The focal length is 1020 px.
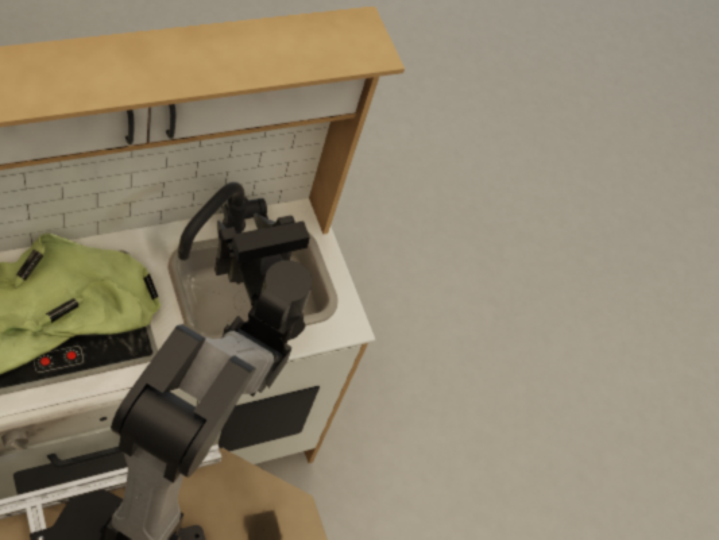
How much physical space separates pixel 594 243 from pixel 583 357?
322 millimetres

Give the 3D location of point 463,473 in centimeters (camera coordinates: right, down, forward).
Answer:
(21.3, 41.6, 208.4)

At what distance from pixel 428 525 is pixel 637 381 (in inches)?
24.35

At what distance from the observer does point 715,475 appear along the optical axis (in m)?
2.205

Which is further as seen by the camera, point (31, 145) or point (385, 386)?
point (385, 386)

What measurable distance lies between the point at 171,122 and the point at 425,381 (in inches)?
41.69

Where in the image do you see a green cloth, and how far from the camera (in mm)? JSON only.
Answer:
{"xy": [113, 297], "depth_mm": 1510}

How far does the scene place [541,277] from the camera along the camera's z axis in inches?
93.98

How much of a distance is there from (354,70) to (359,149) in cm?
118.9

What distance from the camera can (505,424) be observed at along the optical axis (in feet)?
7.097

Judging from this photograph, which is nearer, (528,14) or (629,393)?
(629,393)

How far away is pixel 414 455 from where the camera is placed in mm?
2082

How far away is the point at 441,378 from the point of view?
7.184 feet

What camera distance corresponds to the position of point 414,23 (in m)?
2.745

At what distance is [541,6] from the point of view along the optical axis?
2.889 m

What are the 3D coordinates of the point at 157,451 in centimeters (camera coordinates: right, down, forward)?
(-19.6, 17.6, 98.6)

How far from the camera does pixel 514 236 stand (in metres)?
2.433

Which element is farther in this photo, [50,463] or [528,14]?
[528,14]
